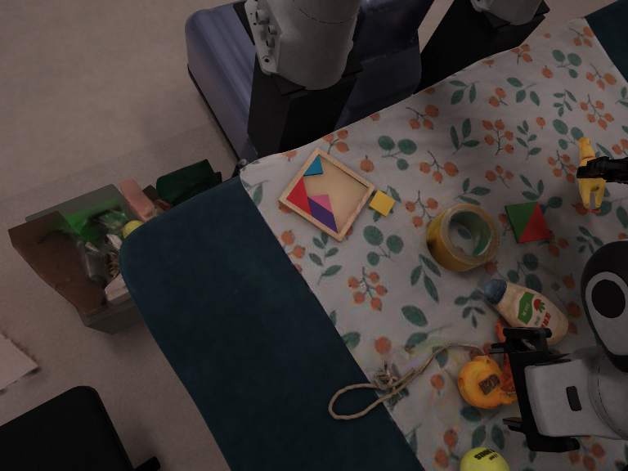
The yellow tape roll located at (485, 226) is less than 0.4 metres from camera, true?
no
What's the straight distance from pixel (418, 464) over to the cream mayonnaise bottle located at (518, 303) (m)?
0.288 metres
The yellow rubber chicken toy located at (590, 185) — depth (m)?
0.761 metres
